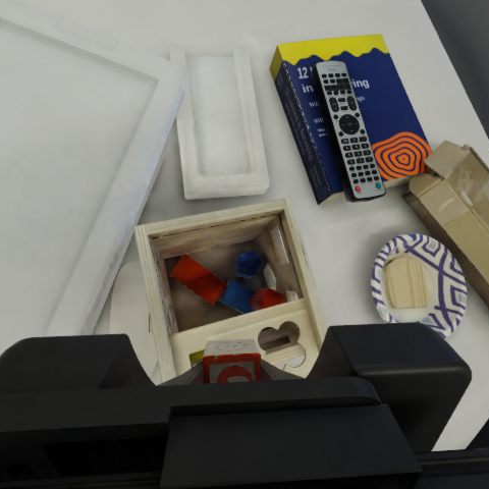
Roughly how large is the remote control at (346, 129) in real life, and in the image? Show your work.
Physical size ≈ 20.6 cm
Edge pixels: (326, 61), (367, 201)
Apparent size = √((367 − 326)² + (201 − 61)²) = 146 px
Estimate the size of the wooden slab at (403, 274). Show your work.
Physical size ≈ 7.5 cm
Edge pixels: (401, 256), (409, 308)
Apparent size = √((409 − 401)² + (308 − 256)²) = 53 px
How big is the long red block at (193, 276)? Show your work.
Physical size ≈ 6.1 cm
Edge pixels: (177, 264), (219, 295)
Apparent size = √((219 − 177)² + (295 − 264)²) = 52 px
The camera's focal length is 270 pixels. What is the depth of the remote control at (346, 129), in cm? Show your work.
Distance = focal length × physical size / apparent size = 270 × 20.6 / 146 = 38.1 cm
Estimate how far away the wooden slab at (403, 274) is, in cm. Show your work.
Distance = focal length × physical size / apparent size = 270 × 7.5 / 53 = 38.2 cm
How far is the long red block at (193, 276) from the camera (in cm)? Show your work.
Distance = focal length × physical size / apparent size = 270 × 6.1 / 52 = 31.7 cm
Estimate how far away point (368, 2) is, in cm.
51.2
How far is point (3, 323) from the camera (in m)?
0.21
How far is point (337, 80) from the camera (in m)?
0.38
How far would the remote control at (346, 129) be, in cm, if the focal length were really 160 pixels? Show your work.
Distance = focal length × physical size / apparent size = 160 × 20.6 / 146 = 22.6 cm
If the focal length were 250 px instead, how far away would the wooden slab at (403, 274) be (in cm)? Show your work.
Distance = focal length × physical size / apparent size = 250 × 7.5 / 53 = 35.4 cm
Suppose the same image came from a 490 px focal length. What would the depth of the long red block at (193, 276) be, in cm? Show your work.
Distance = focal length × physical size / apparent size = 490 × 6.1 / 52 = 57.5 cm
